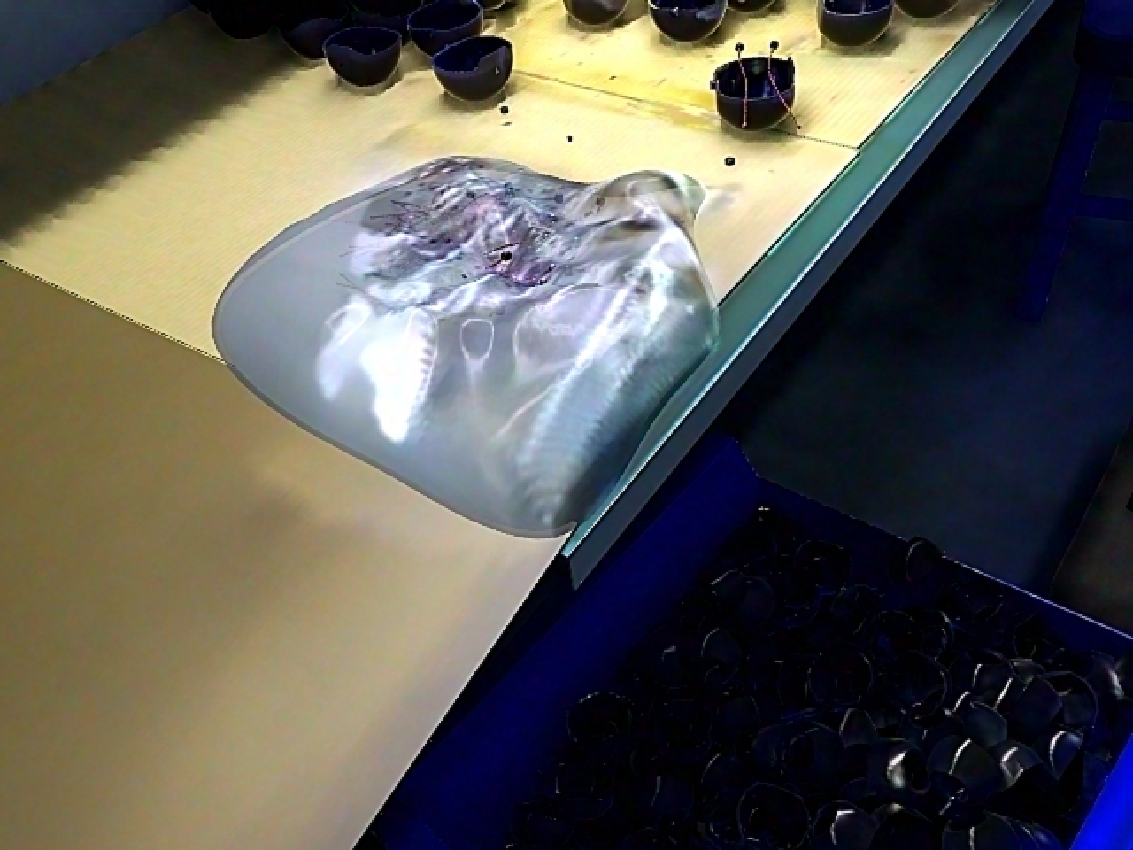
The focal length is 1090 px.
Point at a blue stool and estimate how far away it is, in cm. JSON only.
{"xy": [1102, 38], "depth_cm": 139.9}
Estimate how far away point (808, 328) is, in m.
1.76
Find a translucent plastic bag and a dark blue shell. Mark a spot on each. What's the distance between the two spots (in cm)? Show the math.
Translucent plastic bag: at (569, 346), depth ≈ 59.5 cm
Dark blue shell: at (484, 71), depth ≈ 86.1 cm
Offset across the image ≈ 24.6 cm
Depth offset = 86.1 − 59.5 = 26.6 cm
Total distance = √(offset across the image² + depth offset²) = √(24.6² + 26.6²) = 36.2 cm
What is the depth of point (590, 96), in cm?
87.0
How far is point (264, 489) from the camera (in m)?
0.59
